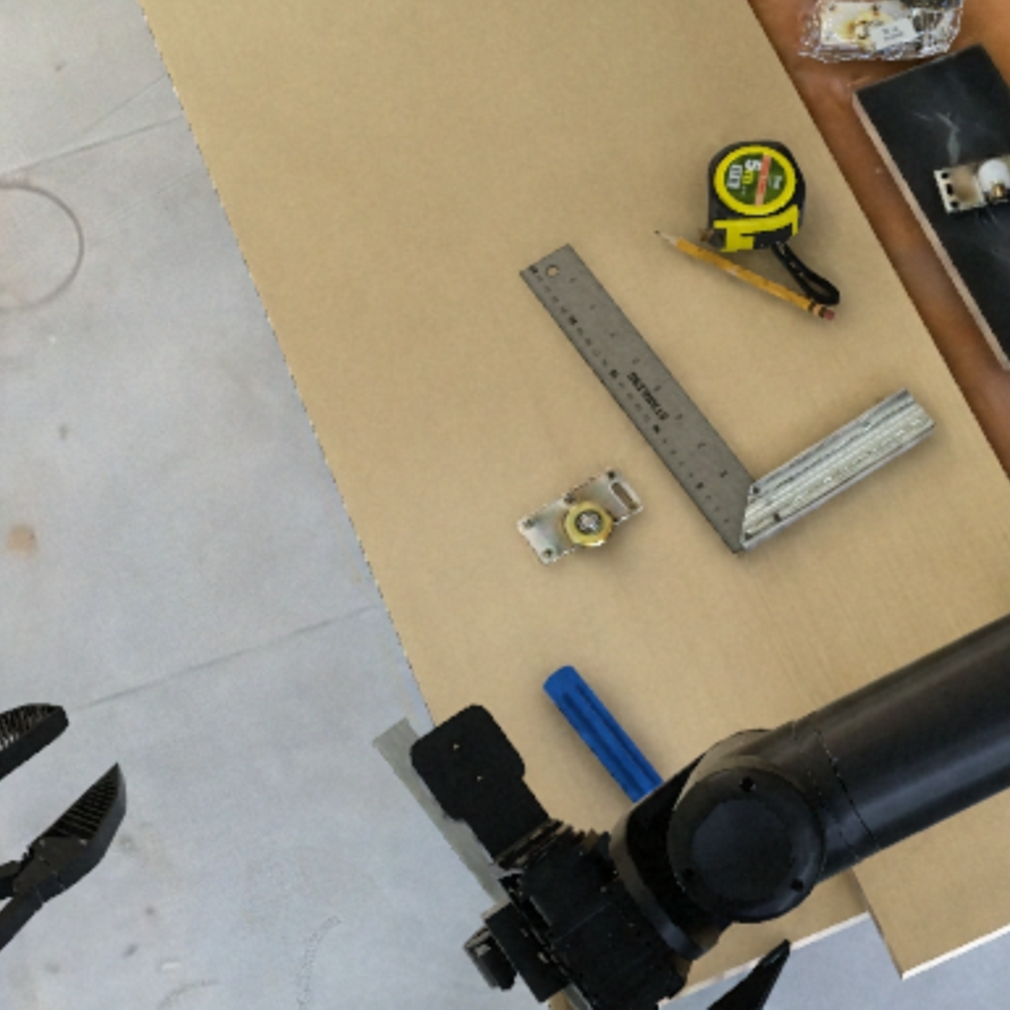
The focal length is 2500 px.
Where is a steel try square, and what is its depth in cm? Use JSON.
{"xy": [701, 473], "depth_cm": 163.1}
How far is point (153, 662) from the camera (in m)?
2.440
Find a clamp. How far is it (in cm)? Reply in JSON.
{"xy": [594, 714], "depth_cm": 153.5}
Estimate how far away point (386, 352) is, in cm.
168.1
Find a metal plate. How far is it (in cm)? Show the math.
Pixel: (594, 512)
Edge pixels: (532, 548), (631, 490)
Size in pixels = √((631 - 532)² + (548 - 490)²) = 115 px
Real size ≈ 7.5 cm
Distance = focal length × real size / size in pixels = 2500 × 7.5 / 115 = 163.0 cm
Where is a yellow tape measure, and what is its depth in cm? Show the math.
Pixel: (746, 177)
Edge pixels: (711, 246), (802, 218)
Size in pixels = √((802 - 711)² + (246 - 218)²) = 95 px
Real size ≈ 6.5 cm
Distance = focal length × real size / size in pixels = 2500 × 6.5 / 95 = 171.1 cm
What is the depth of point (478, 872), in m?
1.501
